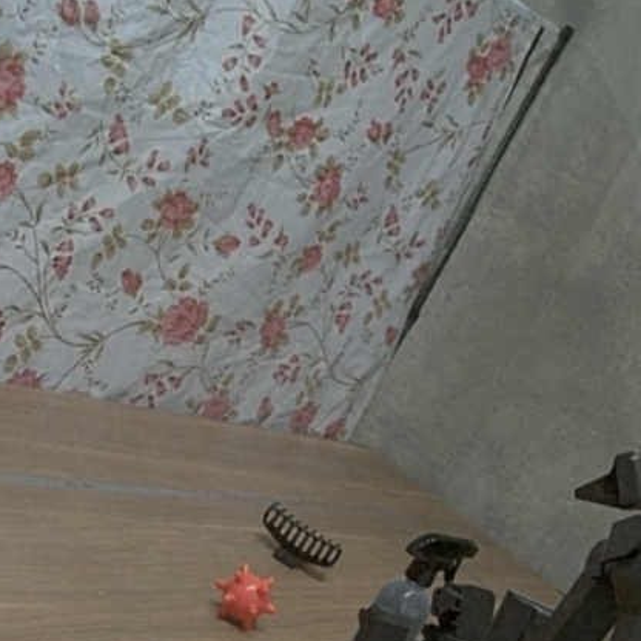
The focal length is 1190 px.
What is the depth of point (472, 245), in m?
2.199
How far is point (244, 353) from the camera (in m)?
1.947
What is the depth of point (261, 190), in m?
1.800
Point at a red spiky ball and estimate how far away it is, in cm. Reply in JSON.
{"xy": [242, 592], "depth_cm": 127.2}
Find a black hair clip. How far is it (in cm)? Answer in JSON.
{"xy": [293, 553], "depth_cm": 152.5}
